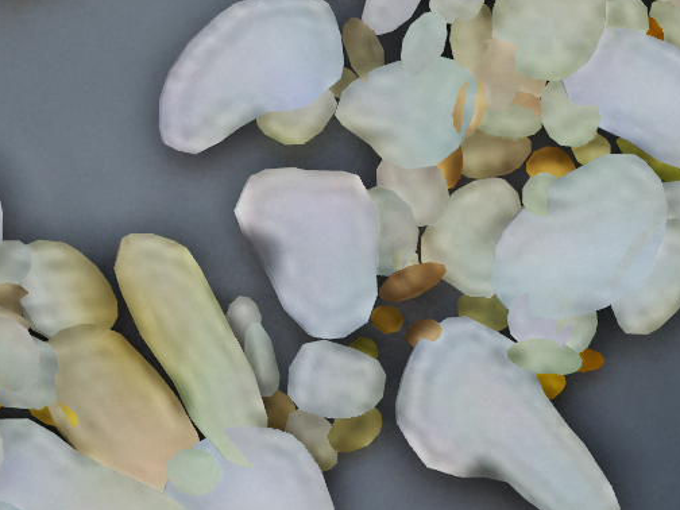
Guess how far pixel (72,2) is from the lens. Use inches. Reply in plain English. Pixel (72,2) lies at roughly 19.8 inches from the camera.
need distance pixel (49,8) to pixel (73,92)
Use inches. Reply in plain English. In the real scene, pixel (49,8) and pixel (73,92) are separated by 0.7 inches, point to point.
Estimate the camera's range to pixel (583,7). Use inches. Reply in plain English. Looking through the camera, pixel (583,7) is about 19.1 inches away.
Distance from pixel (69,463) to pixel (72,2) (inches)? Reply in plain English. Pixel (72,2) and pixel (69,463) sit about 3.7 inches from each other.
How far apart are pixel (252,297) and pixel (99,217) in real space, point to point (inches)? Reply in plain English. Going straight from pixel (252,297) to pixel (99,217) covers 1.2 inches.
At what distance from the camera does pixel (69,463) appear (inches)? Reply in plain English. From the viewpoint of this photo, pixel (69,463) is 17.9 inches away.
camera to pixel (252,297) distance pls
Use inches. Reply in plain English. Along the camera's viewing axis, pixel (252,297) is 18.8 inches out.
